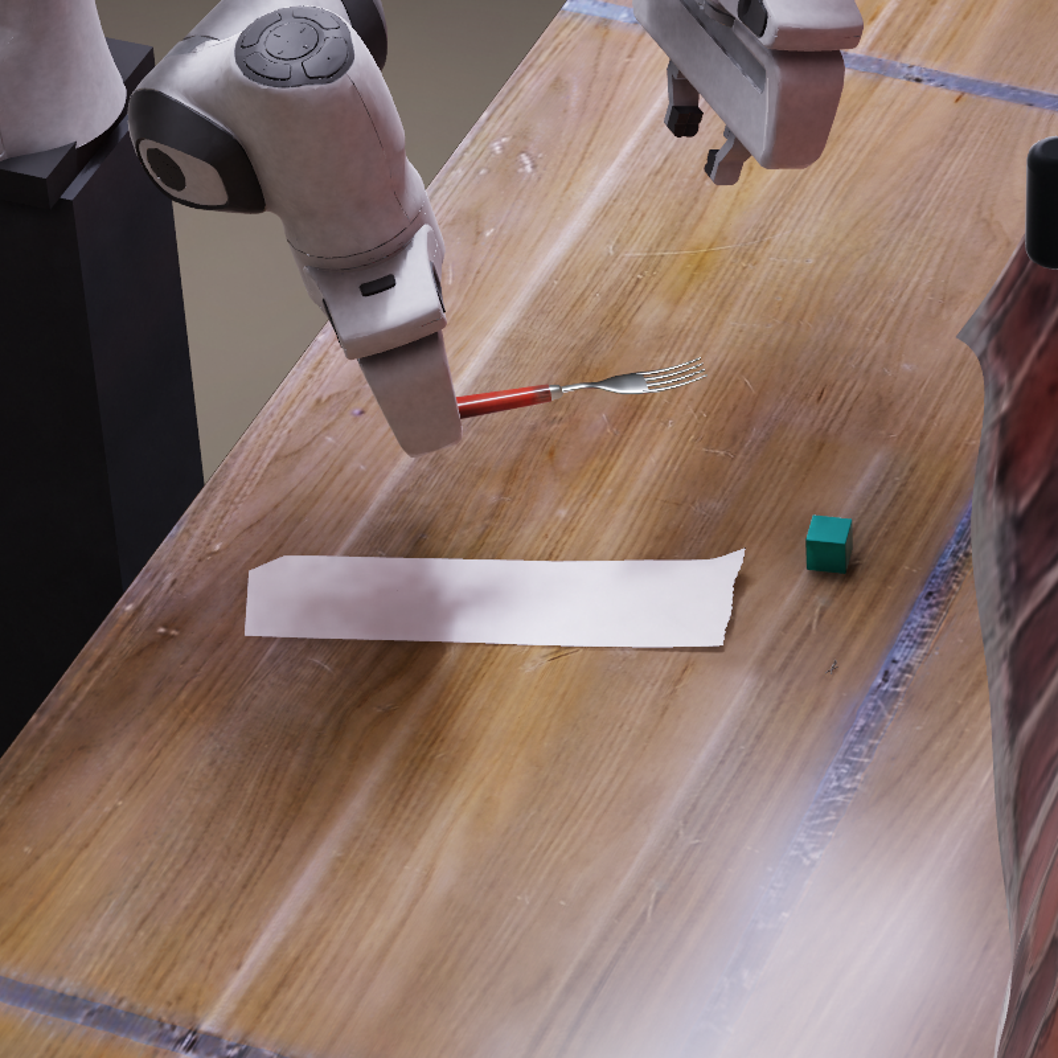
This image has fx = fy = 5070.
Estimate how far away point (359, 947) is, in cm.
294.0
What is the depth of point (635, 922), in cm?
293.6
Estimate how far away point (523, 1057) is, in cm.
286.1
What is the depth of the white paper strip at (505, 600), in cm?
316.7
